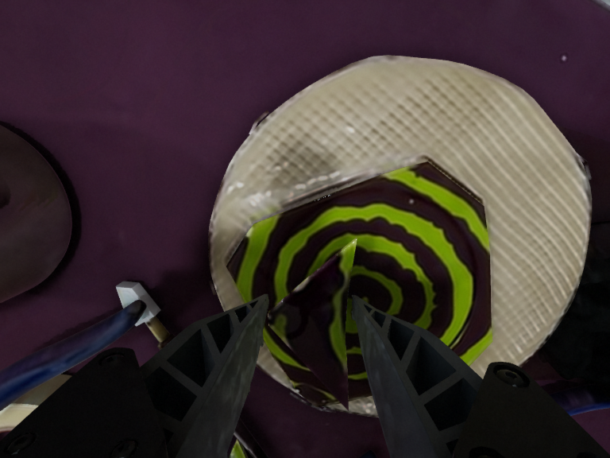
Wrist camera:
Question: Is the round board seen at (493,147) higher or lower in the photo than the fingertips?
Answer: higher

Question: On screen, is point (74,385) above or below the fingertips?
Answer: below

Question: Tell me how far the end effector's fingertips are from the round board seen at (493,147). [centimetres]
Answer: ~11.7 centimetres

